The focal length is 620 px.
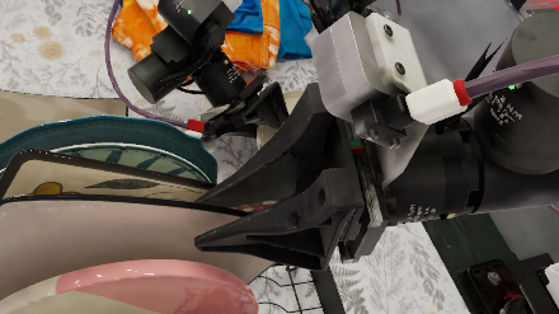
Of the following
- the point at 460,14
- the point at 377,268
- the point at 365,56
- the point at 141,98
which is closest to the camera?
the point at 365,56

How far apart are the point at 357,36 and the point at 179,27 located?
1.680 feet

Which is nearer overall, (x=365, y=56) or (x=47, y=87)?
(x=365, y=56)

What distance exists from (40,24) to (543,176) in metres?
0.845

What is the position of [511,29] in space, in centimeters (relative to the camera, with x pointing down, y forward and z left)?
(-26.1, 130.9, -47.5)

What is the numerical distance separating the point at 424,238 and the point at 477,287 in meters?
0.099

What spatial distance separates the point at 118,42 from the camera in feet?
3.269

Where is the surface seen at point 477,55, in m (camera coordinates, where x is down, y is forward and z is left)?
(-0.197, 1.231, -0.382)

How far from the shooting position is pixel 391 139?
0.904ft

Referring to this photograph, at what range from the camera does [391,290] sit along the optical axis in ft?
2.862

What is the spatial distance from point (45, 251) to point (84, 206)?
6.1 cm

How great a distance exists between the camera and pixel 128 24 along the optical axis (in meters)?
0.983

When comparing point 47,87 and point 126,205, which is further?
point 47,87

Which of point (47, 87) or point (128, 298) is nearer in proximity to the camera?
point (128, 298)

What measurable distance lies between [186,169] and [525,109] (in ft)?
0.814

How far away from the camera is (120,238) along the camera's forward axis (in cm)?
39.4

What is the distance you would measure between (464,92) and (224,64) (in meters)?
0.601

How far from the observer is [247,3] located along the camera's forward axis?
1.013 meters

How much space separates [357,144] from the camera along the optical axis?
315 millimetres

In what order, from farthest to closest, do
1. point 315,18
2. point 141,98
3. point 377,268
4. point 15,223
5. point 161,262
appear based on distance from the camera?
point 315,18 → point 141,98 → point 377,268 → point 161,262 → point 15,223

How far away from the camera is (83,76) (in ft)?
3.075

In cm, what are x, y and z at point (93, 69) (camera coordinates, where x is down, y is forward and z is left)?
(-13.6, 95.1, 28.8)

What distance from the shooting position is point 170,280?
0.388 metres
